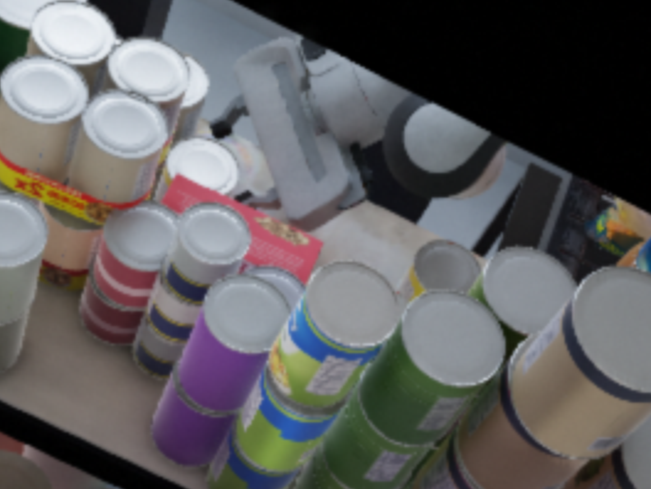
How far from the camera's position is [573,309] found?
38.41 inches

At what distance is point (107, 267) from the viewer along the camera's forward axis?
1.299 m

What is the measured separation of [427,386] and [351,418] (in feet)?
0.434

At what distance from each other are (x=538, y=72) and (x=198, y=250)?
19.75 inches

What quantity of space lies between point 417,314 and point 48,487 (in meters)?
0.748

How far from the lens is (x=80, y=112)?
49.27 inches

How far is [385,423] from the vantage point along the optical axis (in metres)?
1.139

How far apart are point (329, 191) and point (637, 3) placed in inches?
26.84

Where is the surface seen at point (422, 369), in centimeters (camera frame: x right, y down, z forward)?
(7.3, 9.4, 106.4)

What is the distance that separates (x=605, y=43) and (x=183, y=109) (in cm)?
74.0

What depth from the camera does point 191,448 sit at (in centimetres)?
130.4

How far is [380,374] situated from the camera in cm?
112.1

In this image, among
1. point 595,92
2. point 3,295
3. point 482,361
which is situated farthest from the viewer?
point 3,295

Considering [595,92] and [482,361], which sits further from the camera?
[482,361]

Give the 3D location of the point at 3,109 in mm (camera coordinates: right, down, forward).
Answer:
(-277, -116, 1249)

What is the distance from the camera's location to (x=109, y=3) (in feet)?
6.959

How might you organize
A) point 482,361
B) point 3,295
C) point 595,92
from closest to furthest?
point 595,92 < point 482,361 < point 3,295

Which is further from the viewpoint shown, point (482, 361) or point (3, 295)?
point (3, 295)

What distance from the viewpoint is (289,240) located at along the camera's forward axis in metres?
1.361

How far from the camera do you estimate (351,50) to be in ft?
2.672

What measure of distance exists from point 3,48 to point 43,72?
19.2cm

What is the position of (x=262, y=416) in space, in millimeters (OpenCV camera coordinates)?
(-52, 142, 1178)
